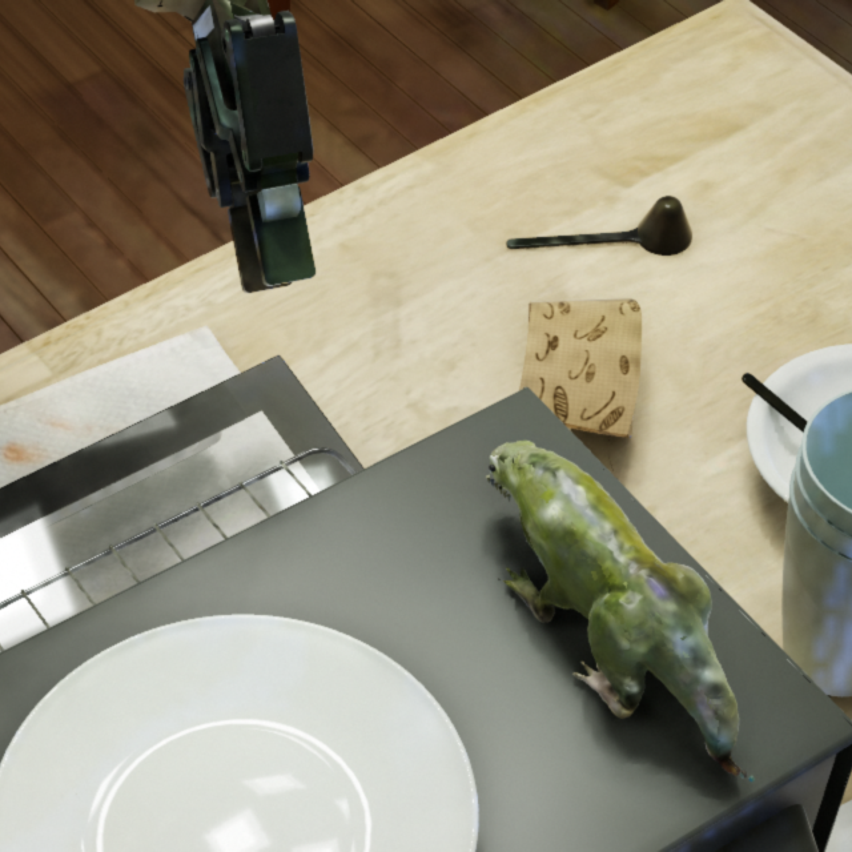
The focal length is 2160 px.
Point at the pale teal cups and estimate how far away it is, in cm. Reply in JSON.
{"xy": [835, 593], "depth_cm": 99.6}
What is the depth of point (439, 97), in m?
2.78
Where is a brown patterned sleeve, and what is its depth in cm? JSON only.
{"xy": [577, 381], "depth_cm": 116.2}
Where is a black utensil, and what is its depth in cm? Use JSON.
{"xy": [675, 230], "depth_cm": 127.8}
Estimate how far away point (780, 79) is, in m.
1.40
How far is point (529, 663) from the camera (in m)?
0.84
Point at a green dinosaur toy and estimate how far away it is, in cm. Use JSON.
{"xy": [618, 594], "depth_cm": 79.6}
